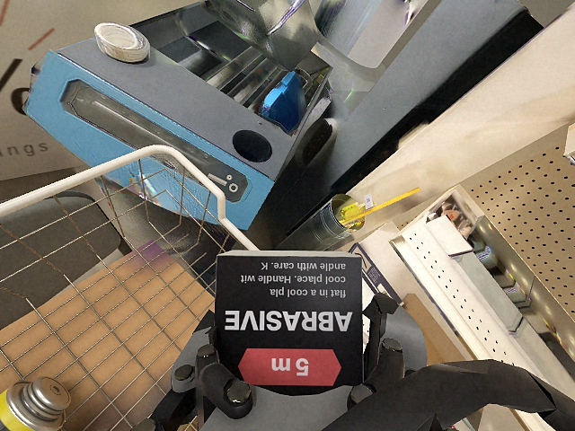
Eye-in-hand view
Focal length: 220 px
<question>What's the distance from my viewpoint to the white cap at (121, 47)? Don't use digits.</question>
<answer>Forty-five centimetres</answer>
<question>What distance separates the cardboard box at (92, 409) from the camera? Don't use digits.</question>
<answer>Twenty-seven centimetres</answer>
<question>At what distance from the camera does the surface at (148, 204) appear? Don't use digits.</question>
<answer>Sixty-seven centimetres</answer>
